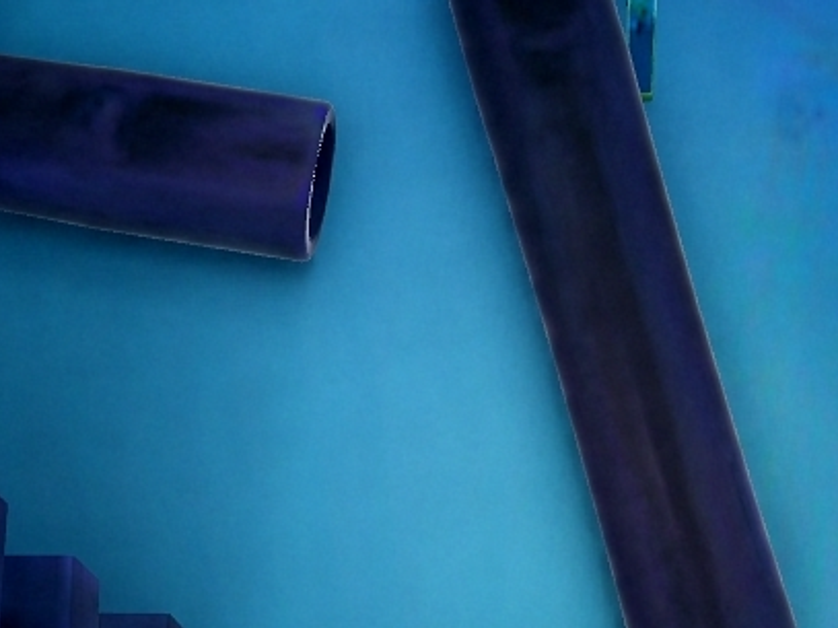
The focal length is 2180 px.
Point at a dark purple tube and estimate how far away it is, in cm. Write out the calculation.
Pixel: (561, 66)
Edge pixels: (556, 369), (704, 327)
Apparent size = √((704 − 556)² + (369 − 327)²) = 154 px
Physical size ≈ 3.0 cm
Depth = focal length × physical size ÷ apparent size = 2180 × 3.0 ÷ 154 = 42.5 cm
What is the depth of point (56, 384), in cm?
45.5
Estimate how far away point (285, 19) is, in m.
0.473
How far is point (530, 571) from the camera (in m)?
0.439
